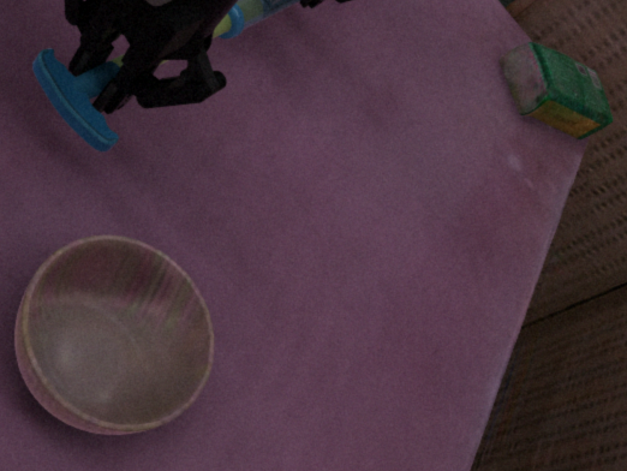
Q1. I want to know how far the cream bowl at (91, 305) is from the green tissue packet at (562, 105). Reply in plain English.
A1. Measured point to point, the cream bowl at (91, 305) and the green tissue packet at (562, 105) are 699mm apart.

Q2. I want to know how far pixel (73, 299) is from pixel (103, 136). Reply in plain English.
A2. Measured point to point, pixel (73, 299) and pixel (103, 136) are 108mm apart.

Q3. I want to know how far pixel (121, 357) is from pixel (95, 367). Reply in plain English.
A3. Measured point to point, pixel (121, 357) and pixel (95, 367) are 20mm apart.

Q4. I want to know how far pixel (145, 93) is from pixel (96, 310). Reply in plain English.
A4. Measured point to point, pixel (145, 93) and pixel (96, 310) are 146mm apart.

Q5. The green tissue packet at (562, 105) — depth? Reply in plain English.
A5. Along the camera's viewing axis, the green tissue packet at (562, 105) is 973mm out.

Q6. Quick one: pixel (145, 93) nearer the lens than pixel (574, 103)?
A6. yes

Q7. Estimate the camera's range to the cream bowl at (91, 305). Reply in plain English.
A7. The scene depth at the cream bowl at (91, 305) is 495mm.

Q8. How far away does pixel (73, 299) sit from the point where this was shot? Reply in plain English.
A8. Looking through the camera, pixel (73, 299) is about 486mm away.

